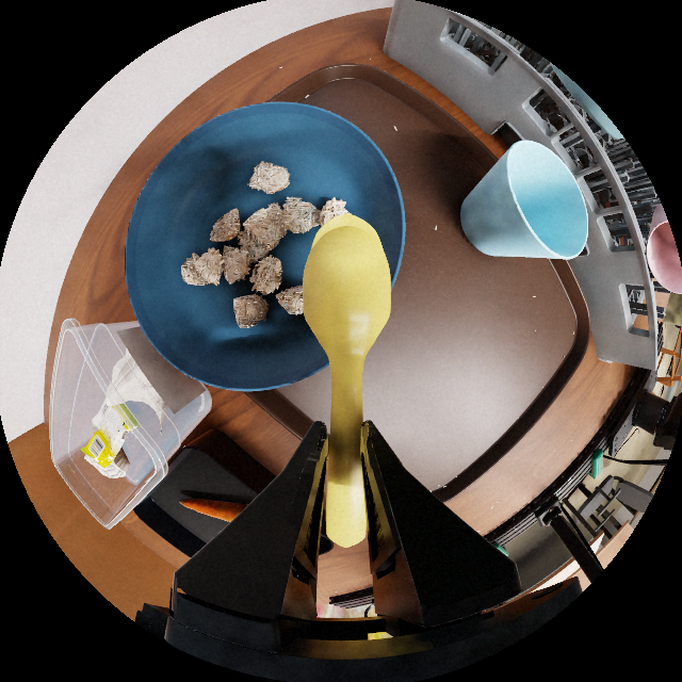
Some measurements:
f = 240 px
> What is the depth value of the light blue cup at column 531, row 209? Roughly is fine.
About 13 centimetres
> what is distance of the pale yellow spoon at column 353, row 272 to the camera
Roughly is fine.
About 8 centimetres
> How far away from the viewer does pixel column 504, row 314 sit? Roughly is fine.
About 18 centimetres
